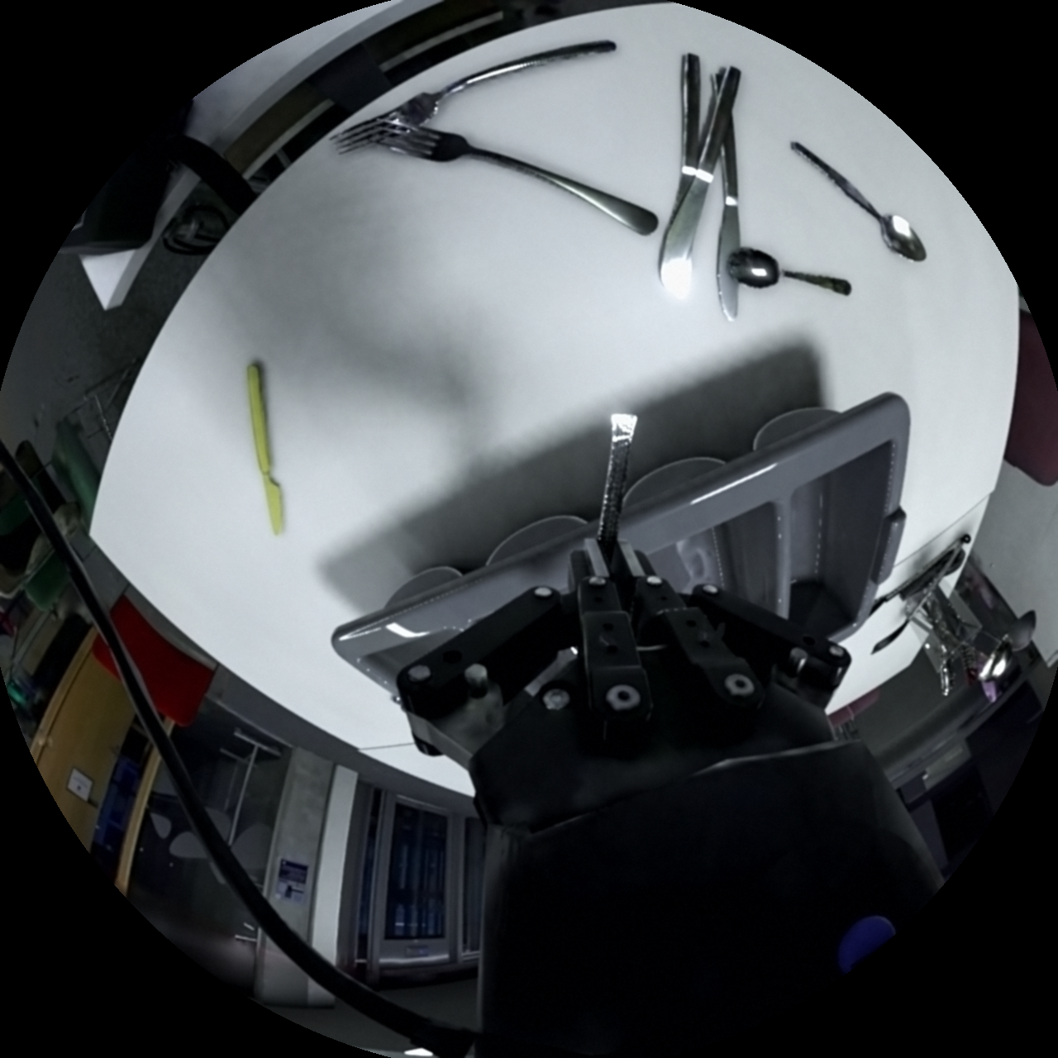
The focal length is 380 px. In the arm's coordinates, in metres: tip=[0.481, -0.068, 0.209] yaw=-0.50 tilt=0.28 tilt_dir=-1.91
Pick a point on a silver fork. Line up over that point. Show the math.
Silver fork: at (631, 217)
Spot straight below the gripper: (566, 429)
Error right in the picture ≈ 0.041 m
Error up in the picture ≈ 0.166 m
Picture right, in the arm's axes = (cos(yaw), sin(yaw)) = (cos(-0.50), sin(-0.50)) = (0.878, -0.479)
Picture up, in the arm's axes = (-sin(yaw), cos(yaw)) = (0.479, 0.878)
Move = error right * picture right + error up * picture up = 0.041 * (0.878, -0.479) + 0.166 * (0.479, 0.878) = (0.116, 0.126) m
Target = tip + move = (0.481, -0.068) + (0.116, 0.126) = (0.597, 0.058) m
Length of the move = sqrt(0.116^2 + 0.126^2) = 0.171 m
Lined up before moving (within 0.02 m)? 0.171 >= 0.02, so no
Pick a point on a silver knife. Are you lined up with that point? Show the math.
Silver knife: at (729, 154)
Spot straight below the gripper: (566, 429)
Error right in the picture ≈ 0.115 m
Error up in the picture ≈ 0.236 m
Picture right, in the arm's axes = (cos(yaw), sin(yaw)) = (cos(-0.50), sin(-0.50)) = (0.878, -0.479)
Picture up, in the arm's axes = (-sin(yaw), cos(yaw)) = (0.479, 0.878)
Move = error right * picture right + error up * picture up = 0.115 * (0.878, -0.479) + 0.236 * (0.479, 0.878) = (0.214, 0.152) m
Target = tip + move = (0.481, -0.068) + (0.214, 0.152) = (0.695, 0.084) m
Length of the move = sqrt(0.214^2 + 0.152^2) = 0.262 m
Lined up (within 0.02 m)? 0.262 >= 0.02, so no
